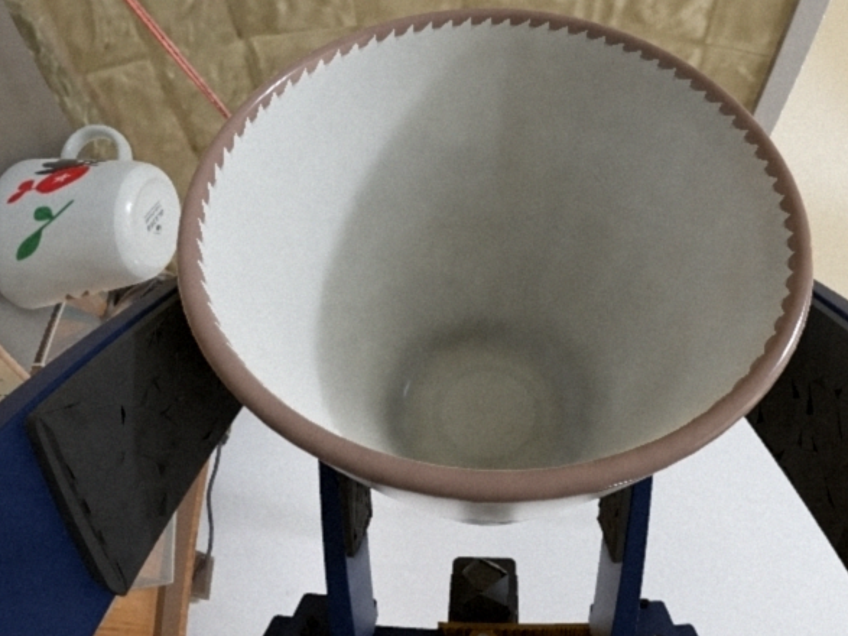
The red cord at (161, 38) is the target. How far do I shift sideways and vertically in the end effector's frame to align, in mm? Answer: The gripper should go 140 mm left and 82 mm up.
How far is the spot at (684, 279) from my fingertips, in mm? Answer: About 37 mm.
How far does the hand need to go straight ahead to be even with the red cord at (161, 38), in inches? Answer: 5.6 in in the pointing direction.
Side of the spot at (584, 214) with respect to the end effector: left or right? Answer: Right for the spot at (584, 214).
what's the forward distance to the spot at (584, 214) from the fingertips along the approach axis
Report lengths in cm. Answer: Around 3.1 cm to go.
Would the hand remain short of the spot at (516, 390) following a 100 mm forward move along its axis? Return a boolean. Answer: False
